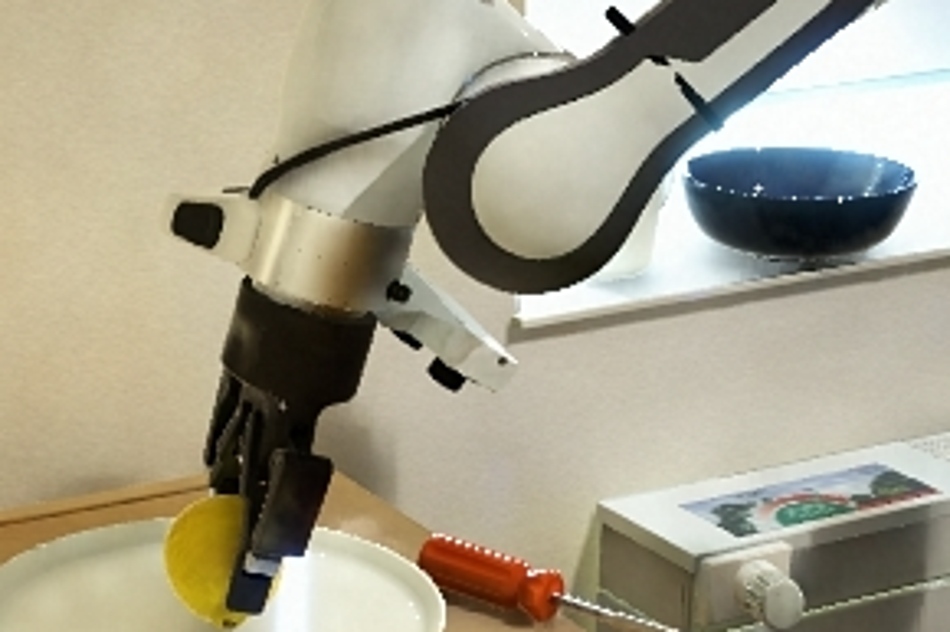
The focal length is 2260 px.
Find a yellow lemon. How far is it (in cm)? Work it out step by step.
Pixel: (201, 577)
Edges: (202, 498), (209, 621)
Apparent size = √((209 - 202)² + (621 - 498)²) = 123 px
Actual size ≈ 6.8 cm
Distance = focal length · actual size / apparent size = 2260 · 6.8 / 123 = 124.9 cm
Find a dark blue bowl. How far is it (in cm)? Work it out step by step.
Pixel: (764, 185)
Edges: (684, 203), (910, 203)
Apparent size = 910 - 684 = 226 px
Actual size ≈ 17.2 cm
Distance = focal length · actual size / apparent size = 2260 · 17.2 / 226 = 172.0 cm
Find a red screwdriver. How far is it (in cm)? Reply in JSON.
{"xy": [509, 574], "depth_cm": 128.3}
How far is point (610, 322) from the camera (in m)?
1.730
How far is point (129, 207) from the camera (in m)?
1.518
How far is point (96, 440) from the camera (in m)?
1.570
